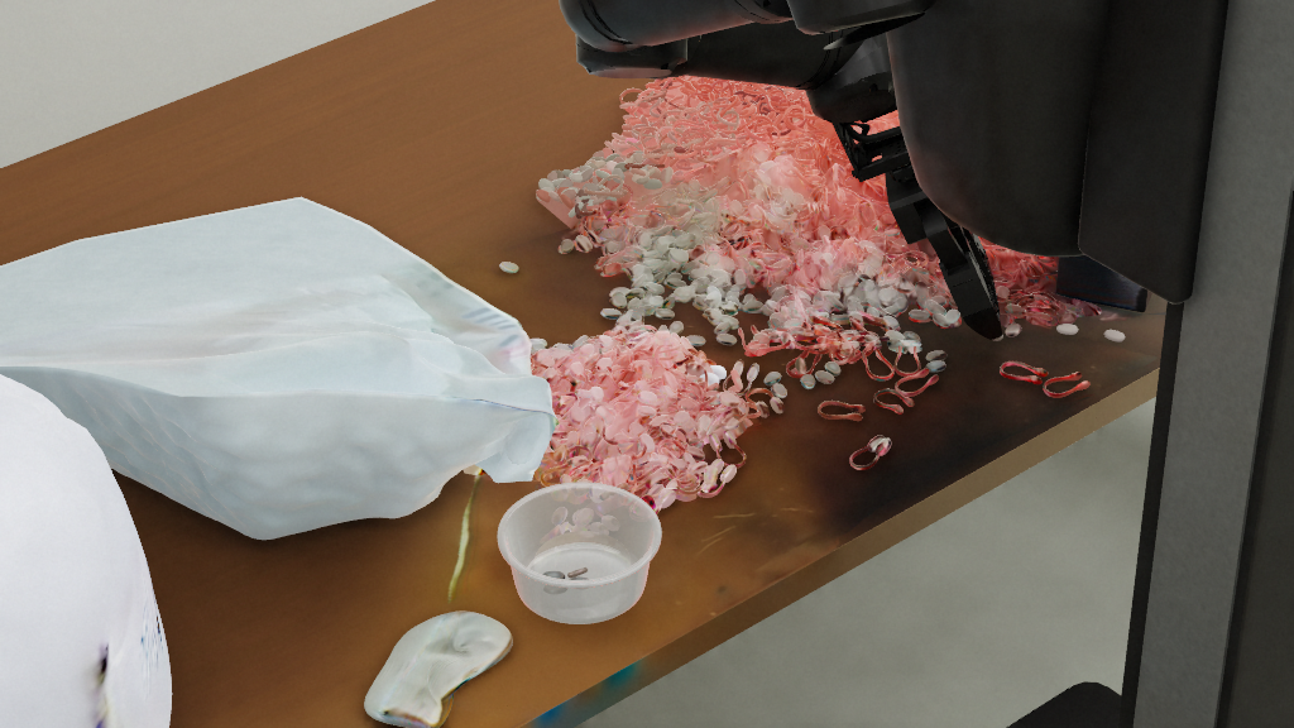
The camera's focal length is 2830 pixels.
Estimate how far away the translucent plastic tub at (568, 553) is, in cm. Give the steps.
True span: about 11.1 cm
Opposite edges: (501, 553), (655, 553)
Apparent span = 655 - 501 = 154 px
Distance from the camera = focal length * true span / apparent span = 2830 * 11.1 / 154 = 204.0 cm
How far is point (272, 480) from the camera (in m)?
2.041
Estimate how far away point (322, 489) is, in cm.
208.4
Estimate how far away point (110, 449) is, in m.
2.140
